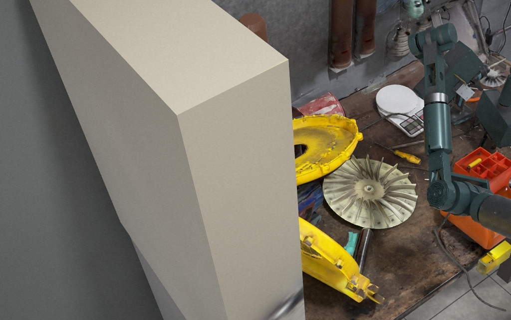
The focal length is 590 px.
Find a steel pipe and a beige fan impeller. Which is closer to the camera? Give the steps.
Steel pipe: pixel (360, 261), depth ≈ 153.7 cm
Beige fan impeller: pixel (364, 189), depth ≈ 170.1 cm
Compare the depths: 153.7 < 170.1
Answer: steel pipe
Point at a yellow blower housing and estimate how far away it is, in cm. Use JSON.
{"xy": [331, 272], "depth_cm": 143.7}
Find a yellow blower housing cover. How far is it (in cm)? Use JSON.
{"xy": [335, 146], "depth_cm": 159.0}
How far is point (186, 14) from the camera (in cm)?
81.7
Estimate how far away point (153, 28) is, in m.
0.800
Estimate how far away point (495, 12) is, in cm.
219.7
